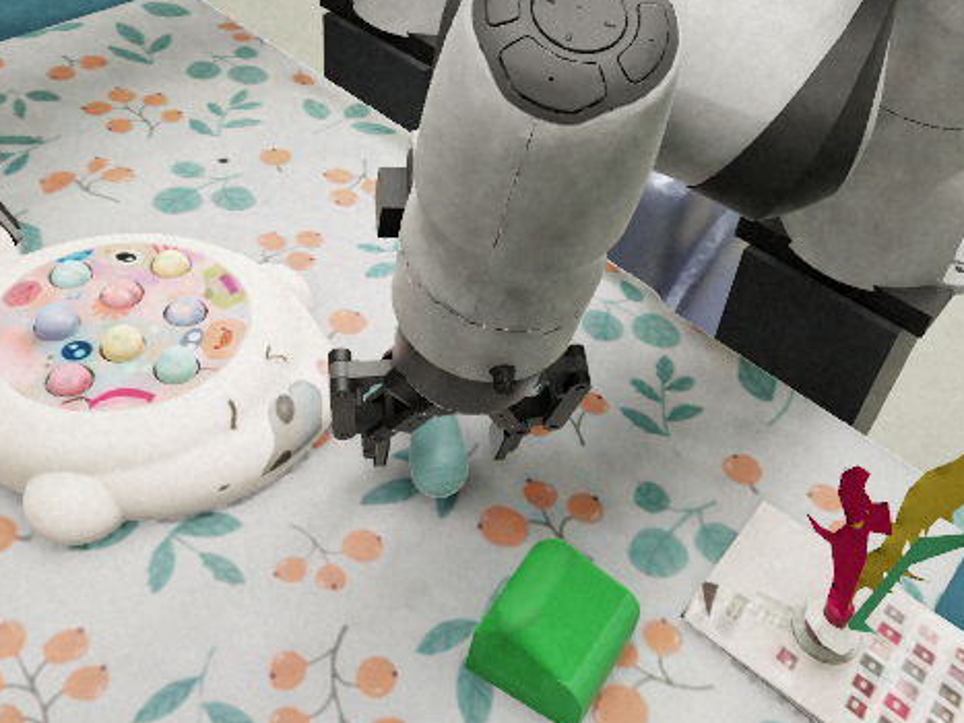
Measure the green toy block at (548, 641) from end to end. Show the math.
Physical span: about 7.8 cm
Opposite edges: (514, 698), (596, 564)
Span in the image = sqrt((596 - 514)^2 + (698 - 564)^2) = 157 px
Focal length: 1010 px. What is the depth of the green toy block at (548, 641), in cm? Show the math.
Distance from the camera = focal length * physical span / span in the image = 1010 * 7.8 / 157 = 50.2 cm
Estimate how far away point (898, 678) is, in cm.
55.0
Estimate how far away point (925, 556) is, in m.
0.47
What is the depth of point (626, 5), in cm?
33.0
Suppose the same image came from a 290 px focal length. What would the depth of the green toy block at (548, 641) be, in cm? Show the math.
Distance from the camera = focal length * physical span / span in the image = 290 * 7.8 / 157 = 14.4 cm
